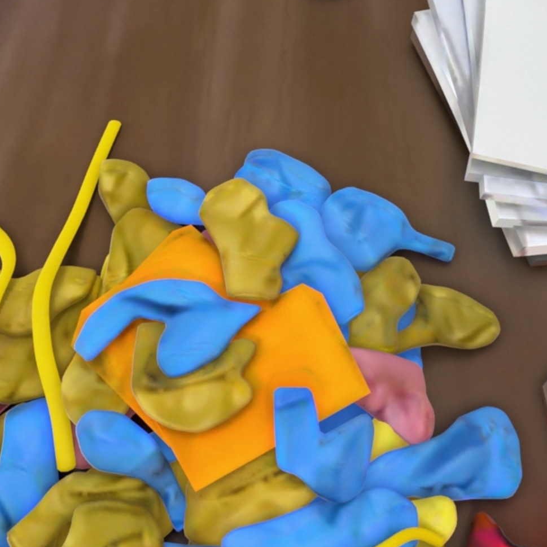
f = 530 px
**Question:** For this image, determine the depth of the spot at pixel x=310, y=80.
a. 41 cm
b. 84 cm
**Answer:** a. 41 cm

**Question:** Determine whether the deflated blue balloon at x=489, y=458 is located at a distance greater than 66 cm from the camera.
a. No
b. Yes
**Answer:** a. No

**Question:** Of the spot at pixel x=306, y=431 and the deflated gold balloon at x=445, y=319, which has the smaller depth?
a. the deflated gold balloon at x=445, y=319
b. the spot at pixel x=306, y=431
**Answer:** b. the spot at pixel x=306, y=431

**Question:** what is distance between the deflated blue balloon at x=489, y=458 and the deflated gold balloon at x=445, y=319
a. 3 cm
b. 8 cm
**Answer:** b. 8 cm

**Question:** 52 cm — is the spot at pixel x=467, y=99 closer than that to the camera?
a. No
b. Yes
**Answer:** b. Yes

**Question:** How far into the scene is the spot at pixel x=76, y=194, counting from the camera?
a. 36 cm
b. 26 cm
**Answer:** a. 36 cm

